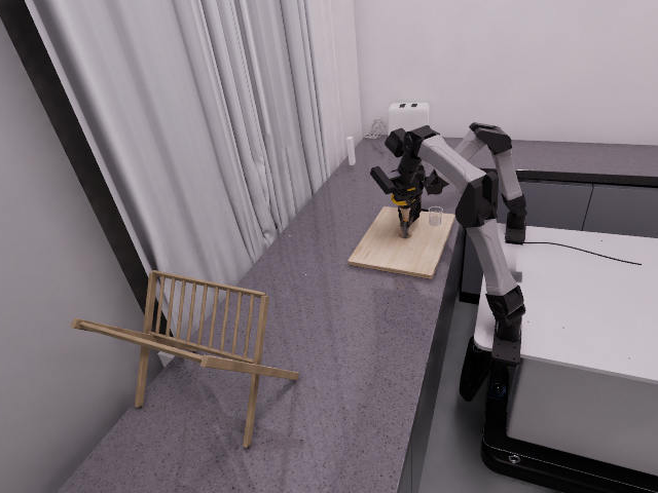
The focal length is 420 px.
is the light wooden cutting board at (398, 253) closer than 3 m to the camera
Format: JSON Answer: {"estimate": true}
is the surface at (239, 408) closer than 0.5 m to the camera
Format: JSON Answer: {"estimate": false}
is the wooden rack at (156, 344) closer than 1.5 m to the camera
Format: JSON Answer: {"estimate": true}
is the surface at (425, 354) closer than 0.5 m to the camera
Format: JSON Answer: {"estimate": false}
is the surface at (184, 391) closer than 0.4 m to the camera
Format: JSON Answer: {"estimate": false}
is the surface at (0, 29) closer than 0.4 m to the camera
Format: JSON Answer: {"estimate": false}
